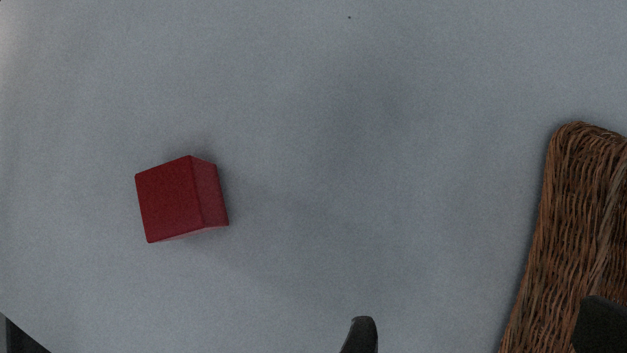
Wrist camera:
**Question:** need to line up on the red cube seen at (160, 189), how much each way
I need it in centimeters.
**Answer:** left 17.6 cm; up 2.2 cm

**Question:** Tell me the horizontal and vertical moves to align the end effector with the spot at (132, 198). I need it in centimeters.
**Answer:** left 23.4 cm; up 0.2 cm

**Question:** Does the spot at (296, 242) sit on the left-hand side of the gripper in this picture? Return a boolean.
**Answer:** true

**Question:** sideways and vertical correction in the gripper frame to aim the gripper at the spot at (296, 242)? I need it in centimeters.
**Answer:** left 8.8 cm; down 2.7 cm

